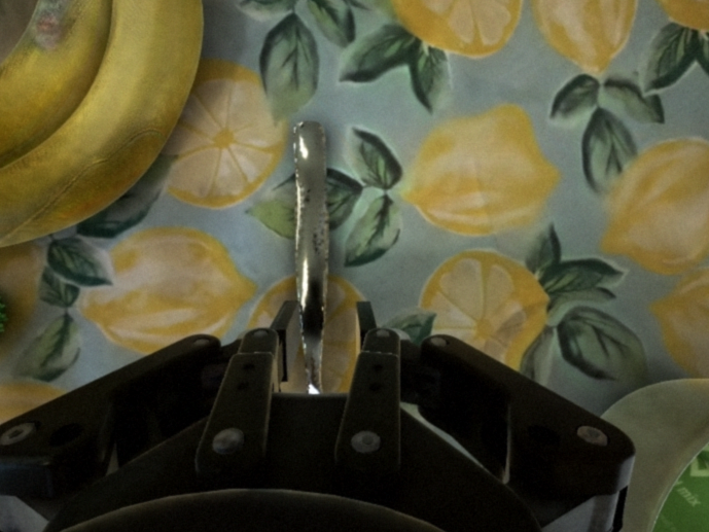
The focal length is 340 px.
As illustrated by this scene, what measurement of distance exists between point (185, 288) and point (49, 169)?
76 mm

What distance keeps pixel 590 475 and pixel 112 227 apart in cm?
21.0

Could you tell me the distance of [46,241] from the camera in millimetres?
171

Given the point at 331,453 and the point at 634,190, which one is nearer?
the point at 331,453

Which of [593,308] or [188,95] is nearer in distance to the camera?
[188,95]

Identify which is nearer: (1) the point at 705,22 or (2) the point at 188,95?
(2) the point at 188,95

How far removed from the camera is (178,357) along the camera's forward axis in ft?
0.333

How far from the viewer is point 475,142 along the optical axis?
187mm

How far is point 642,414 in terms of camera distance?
15.6cm

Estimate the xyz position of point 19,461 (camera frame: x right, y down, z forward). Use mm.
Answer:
(-64, 37, 64)

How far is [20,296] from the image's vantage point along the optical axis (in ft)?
0.553

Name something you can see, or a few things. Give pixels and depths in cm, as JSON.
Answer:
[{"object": "silver utensil", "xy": [312, 331], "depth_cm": 17.0}]

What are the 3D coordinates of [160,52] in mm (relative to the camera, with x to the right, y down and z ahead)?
(-84, -93, 142)

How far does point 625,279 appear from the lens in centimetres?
19.3

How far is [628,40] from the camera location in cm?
19.2

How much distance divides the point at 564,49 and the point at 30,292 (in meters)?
0.315

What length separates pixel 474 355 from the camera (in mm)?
104

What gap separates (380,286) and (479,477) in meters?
0.124
